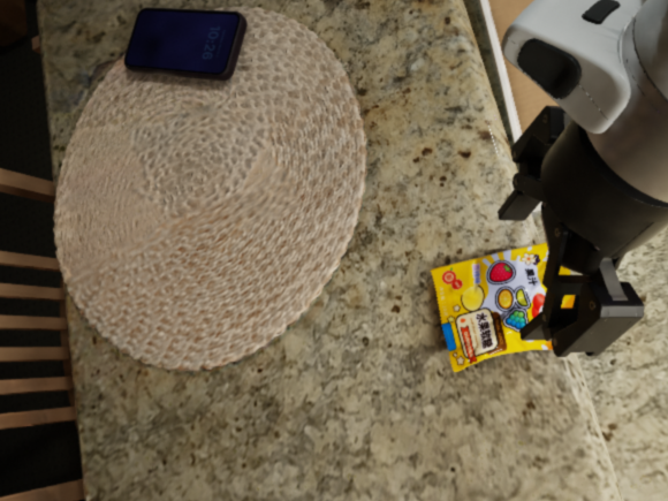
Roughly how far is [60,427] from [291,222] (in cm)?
165.8

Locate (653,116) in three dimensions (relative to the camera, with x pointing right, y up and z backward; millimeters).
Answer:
(129, 54, -241)

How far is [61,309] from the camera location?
97.5cm

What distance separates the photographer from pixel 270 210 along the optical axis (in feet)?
1.966

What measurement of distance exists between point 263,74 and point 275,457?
14.65 inches

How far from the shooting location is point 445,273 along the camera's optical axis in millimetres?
509

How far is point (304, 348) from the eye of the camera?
0.565 m

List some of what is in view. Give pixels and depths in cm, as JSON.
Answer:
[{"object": "black phone", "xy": [204, 48], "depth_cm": 65.1}, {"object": "round placemat", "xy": [198, 276], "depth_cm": 62.0}]

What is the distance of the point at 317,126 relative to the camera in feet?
1.947

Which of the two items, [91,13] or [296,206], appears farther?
[91,13]

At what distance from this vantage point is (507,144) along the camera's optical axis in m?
0.528

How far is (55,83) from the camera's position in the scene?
2.492ft

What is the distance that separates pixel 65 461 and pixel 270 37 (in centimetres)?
169.5

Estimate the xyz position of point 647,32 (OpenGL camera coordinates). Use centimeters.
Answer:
(12.5, 8.7, -23.7)

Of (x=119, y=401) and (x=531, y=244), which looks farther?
(x=119, y=401)

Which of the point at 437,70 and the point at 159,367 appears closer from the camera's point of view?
the point at 437,70

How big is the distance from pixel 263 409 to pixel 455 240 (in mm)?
234

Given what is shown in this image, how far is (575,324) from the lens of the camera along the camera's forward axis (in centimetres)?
34.1
